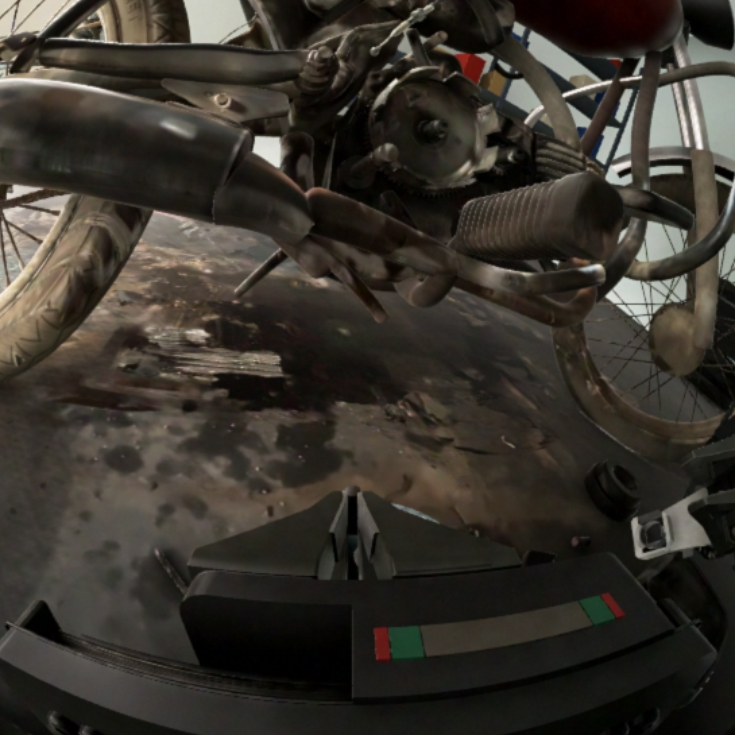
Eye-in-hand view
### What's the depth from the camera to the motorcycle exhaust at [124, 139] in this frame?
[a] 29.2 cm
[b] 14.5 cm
[b]

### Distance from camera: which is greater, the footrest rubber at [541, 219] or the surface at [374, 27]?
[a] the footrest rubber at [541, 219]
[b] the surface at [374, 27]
[b]

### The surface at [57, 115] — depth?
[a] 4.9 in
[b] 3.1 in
[a]

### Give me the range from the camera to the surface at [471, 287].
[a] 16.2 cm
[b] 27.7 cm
[b]

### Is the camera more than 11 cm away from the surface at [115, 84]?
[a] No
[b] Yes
[b]

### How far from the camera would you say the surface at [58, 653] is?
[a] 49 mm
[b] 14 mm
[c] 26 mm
[c]

